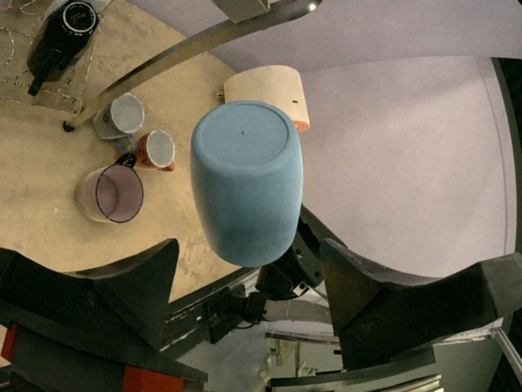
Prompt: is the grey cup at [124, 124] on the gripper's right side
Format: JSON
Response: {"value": false}

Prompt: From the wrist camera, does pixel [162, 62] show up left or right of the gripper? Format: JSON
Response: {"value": "left"}

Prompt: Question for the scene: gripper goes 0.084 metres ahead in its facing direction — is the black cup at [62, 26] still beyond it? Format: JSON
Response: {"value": true}

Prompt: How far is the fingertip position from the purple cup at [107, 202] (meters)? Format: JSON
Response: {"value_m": 0.363}

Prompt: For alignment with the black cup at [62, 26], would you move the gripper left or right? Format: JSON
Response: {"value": "left"}

